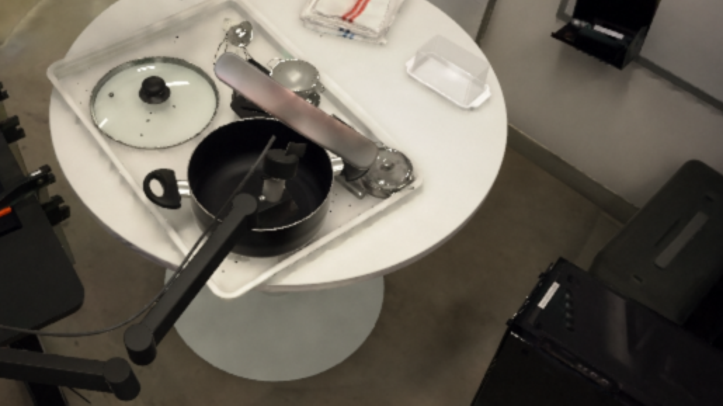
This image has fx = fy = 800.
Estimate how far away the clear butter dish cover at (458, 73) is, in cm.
166.2
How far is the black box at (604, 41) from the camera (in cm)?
190.0
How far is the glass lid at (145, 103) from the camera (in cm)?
151.9
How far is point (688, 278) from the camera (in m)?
1.791
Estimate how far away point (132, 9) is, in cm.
175.7
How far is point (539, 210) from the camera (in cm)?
237.9
